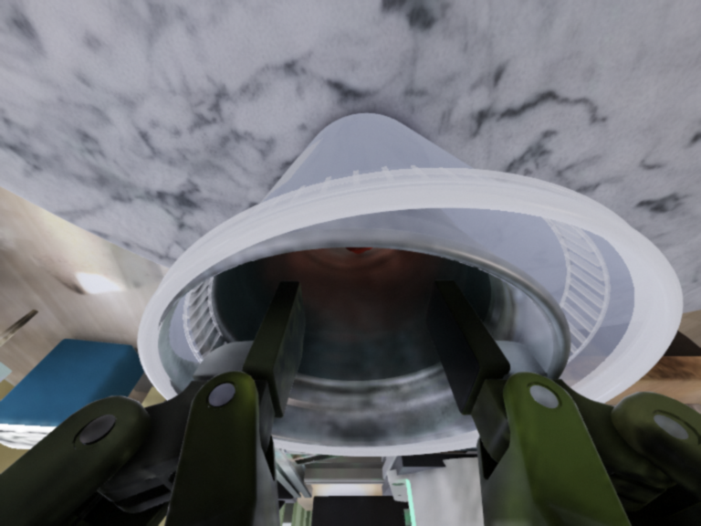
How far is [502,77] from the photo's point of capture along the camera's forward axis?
133 mm

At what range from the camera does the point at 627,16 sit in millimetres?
118

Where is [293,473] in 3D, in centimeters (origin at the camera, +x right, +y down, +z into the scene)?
(-8.2, 30.4, 35.5)

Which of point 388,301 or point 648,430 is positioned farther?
point 388,301

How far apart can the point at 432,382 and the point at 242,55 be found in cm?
18.0

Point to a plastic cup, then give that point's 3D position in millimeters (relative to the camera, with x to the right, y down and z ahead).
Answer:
(633, 330), at (60, 14, 52)

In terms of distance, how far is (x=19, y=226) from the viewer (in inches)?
41.36

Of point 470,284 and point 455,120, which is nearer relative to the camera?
point 470,284

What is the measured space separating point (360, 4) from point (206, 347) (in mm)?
159

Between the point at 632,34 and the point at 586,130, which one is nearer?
the point at 632,34

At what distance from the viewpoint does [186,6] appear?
11.5cm

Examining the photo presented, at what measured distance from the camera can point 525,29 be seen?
0.396ft

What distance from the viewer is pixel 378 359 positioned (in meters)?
0.11

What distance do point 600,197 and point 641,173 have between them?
2.4 centimetres

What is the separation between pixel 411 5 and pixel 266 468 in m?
0.18

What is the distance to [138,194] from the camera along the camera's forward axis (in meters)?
0.17

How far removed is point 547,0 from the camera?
0.11 metres

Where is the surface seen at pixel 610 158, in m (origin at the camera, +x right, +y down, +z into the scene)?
(0.169, -0.068, 0.160)
